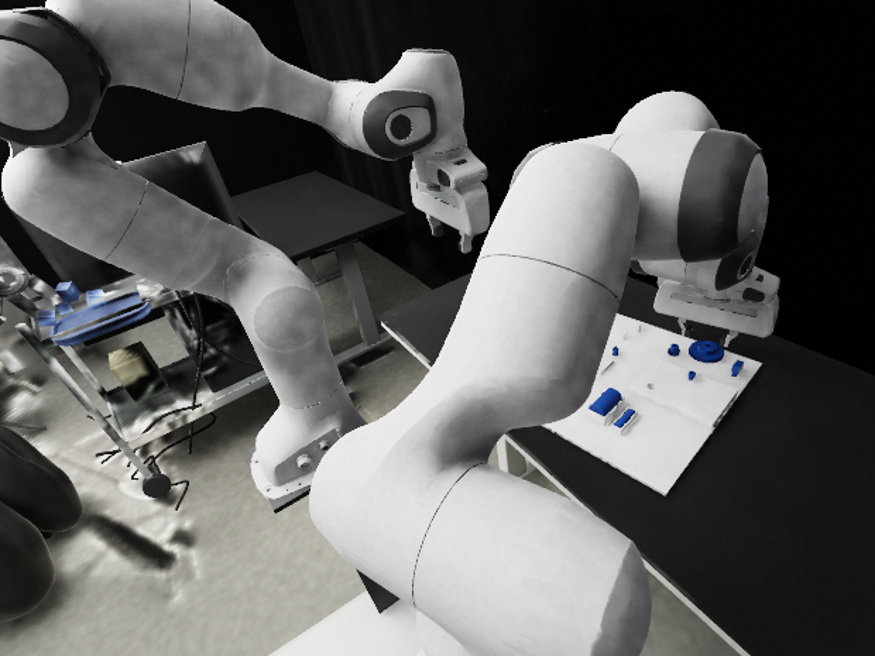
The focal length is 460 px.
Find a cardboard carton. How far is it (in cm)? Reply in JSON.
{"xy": [147, 361], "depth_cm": 189.3}
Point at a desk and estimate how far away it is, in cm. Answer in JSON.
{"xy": [336, 223], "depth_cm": 219.1}
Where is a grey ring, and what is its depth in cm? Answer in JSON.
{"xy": [0, 287], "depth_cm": 145.5}
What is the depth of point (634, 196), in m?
0.323
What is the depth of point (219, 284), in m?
0.657
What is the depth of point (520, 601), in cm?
25.3
